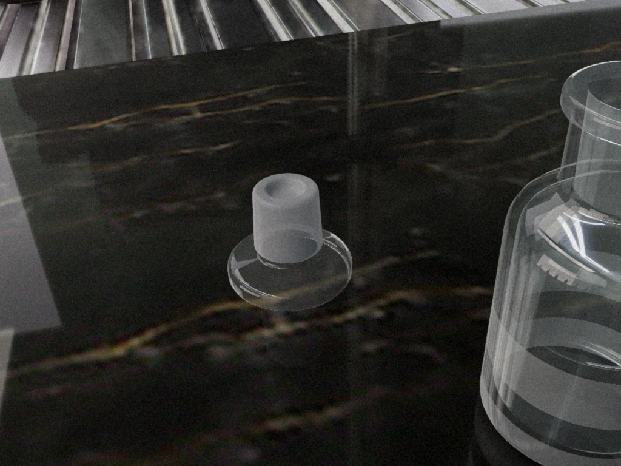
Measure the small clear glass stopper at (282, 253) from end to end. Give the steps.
True size ~ 3.7 cm
Edges: (252, 191), (310, 308)
Size in pixels = sqrt((310 - 252)**2 + (308 - 191)**2) = 131 px
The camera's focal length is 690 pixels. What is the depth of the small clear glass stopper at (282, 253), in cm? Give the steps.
Depth = focal length * true size / size in pixels = 690 * 3.7 / 131 = 19.5 cm
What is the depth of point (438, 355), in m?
0.184
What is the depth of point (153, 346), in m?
0.190
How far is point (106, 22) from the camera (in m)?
0.427
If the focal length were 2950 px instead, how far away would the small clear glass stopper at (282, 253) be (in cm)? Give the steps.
Depth = focal length * true size / size in pixels = 2950 * 3.7 / 131 = 83.3 cm
